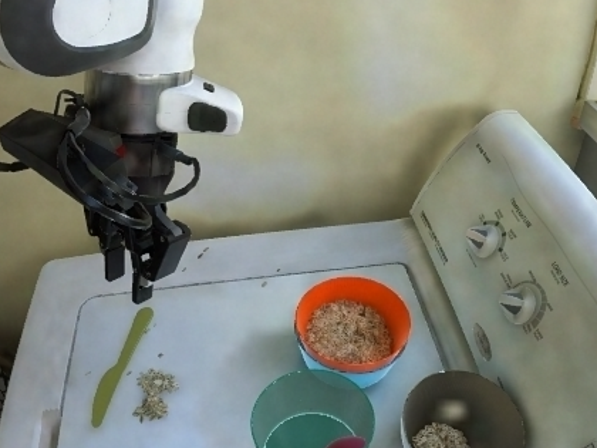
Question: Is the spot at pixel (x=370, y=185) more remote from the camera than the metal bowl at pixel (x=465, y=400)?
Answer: yes

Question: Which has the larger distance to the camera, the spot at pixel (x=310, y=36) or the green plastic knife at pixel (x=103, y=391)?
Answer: The spot at pixel (x=310, y=36), I'd say.

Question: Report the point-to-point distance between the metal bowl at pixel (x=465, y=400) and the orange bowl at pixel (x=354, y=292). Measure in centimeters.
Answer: Just about 17.0cm.

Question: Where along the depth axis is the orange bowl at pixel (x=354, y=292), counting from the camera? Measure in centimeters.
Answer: Somewhere near 54.5cm.

